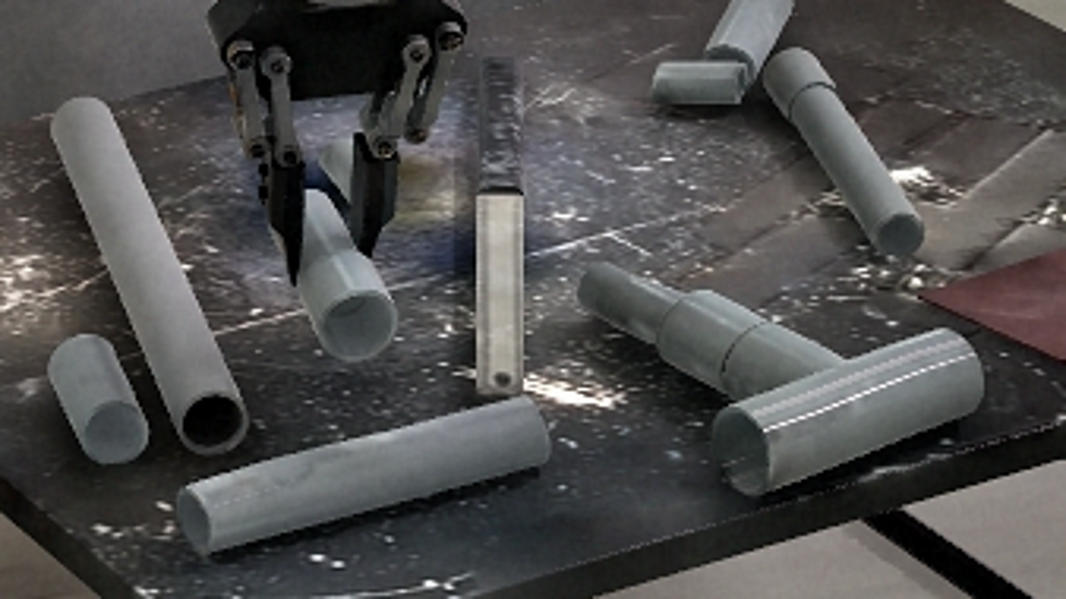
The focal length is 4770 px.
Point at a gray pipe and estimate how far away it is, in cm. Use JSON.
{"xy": [326, 279], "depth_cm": 176.6}
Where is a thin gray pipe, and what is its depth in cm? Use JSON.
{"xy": [805, 93], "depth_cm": 201.8}
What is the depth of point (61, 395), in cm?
179.1
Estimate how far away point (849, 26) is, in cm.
213.4
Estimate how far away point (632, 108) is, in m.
2.056
